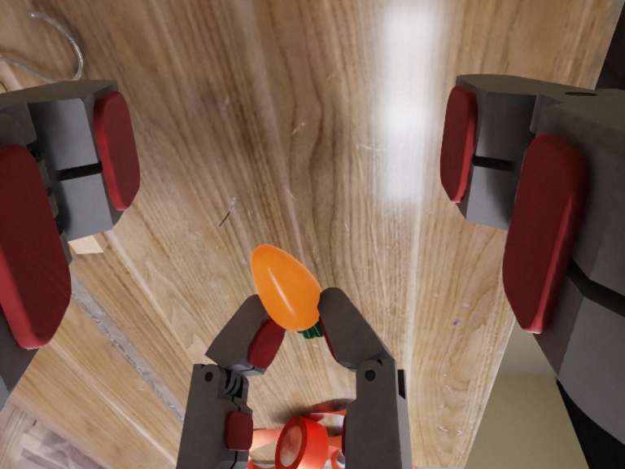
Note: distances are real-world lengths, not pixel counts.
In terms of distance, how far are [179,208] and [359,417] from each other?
238mm

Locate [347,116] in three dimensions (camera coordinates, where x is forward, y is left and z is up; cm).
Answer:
(30.0, -2.5, 8.4)

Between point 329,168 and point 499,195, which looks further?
point 329,168

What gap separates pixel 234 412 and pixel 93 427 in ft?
2.070

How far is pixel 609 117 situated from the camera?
0.210ft

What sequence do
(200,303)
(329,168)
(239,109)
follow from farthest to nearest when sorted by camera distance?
1. (200,303)
2. (329,168)
3. (239,109)

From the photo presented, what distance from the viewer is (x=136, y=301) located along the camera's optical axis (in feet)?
1.542

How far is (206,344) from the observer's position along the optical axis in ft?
1.726

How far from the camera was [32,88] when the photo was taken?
0.385 ft

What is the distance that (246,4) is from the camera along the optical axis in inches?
9.96

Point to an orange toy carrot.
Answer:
(299, 305)

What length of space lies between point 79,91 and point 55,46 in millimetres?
216

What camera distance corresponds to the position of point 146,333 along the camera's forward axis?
51.5cm

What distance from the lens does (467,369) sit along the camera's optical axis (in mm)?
535

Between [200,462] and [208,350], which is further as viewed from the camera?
[208,350]

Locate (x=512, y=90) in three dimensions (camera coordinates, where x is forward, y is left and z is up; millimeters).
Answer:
(103, -49, 35)

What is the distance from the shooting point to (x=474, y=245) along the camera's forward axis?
1.257 ft

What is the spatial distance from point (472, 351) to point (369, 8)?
406 mm
